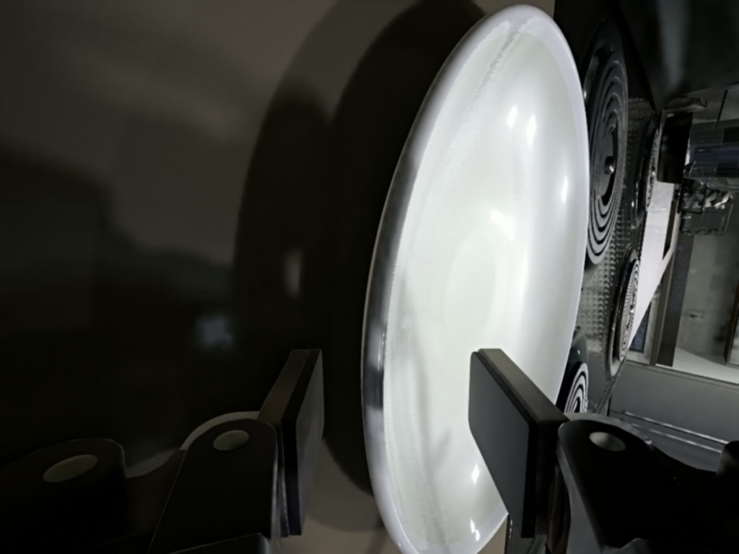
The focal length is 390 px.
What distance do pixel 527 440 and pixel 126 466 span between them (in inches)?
2.85

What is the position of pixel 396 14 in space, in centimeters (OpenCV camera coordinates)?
(0.8, -7.8, 11.6)

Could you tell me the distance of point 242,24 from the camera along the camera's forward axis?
7.9 centimetres

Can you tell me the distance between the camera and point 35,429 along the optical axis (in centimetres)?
6.2

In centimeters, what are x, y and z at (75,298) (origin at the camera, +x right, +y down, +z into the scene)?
(-4.8, 0.3, 6.3)

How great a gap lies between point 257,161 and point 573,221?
19.6 cm

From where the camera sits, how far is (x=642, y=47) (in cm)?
45.3

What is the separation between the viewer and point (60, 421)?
0.064 meters

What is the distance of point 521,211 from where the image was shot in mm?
198

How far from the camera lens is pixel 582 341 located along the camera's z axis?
1.394ft

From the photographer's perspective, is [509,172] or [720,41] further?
[720,41]

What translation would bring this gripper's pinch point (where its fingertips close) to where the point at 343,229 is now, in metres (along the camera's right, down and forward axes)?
(-0.015, -0.041, 0.008)

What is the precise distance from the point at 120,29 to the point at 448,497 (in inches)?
6.65

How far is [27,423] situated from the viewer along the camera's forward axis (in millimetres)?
61

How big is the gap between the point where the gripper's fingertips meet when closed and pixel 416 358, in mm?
36

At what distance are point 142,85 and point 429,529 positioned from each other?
142 millimetres

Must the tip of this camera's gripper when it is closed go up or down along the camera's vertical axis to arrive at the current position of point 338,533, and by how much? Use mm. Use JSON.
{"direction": "down", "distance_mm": 56}

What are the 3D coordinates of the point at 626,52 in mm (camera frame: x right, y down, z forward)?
(283, -247, 431)

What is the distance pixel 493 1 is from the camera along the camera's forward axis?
16.2cm

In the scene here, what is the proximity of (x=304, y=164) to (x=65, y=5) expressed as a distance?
0.163 feet

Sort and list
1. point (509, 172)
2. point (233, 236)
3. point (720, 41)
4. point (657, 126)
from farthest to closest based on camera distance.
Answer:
point (657, 126) > point (720, 41) > point (509, 172) > point (233, 236)

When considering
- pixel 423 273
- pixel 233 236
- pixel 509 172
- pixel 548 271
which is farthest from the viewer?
pixel 548 271

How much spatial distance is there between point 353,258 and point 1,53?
8.1 centimetres

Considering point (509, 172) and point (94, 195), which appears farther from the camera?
point (509, 172)

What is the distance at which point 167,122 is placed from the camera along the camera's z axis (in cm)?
7.1

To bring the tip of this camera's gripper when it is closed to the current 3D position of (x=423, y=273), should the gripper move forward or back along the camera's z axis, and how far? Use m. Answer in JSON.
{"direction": "forward", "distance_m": 0.032}

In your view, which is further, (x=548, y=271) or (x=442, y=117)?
(x=548, y=271)
